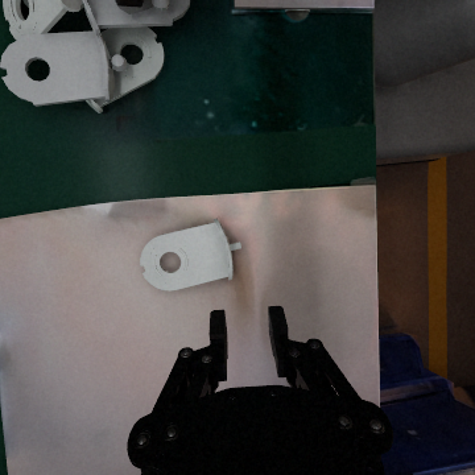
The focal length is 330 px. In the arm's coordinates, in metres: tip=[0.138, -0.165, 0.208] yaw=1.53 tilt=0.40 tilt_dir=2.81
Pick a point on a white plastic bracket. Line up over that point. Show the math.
White plastic bracket: pixel (81, 81)
Going straight down, the gripper lands at: (224, 275)
Error right in the image ~ -0.107 m
Error up in the image ~ 0.178 m
Image right, in the arm's axes = (cos(yaw), sin(yaw)) = (cos(1.53), sin(1.53)) = (0.041, 0.999)
Image up, in the arm's axes = (-sin(yaw), cos(yaw)) = (-0.999, 0.041)
Move = error right * image right + error up * image up = -0.107 * (0.041, 0.999) + 0.178 * (-0.999, 0.041) = (-0.182, -0.100) m
Goal = tip + move = (0.138, -0.165) + (-0.182, -0.100) = (-0.044, -0.265) m
Length of the move = sqrt((-0.182)**2 + (-0.100)**2) = 0.208 m
Already lined up (within 0.02 m)? 0.208 >= 0.02, so no
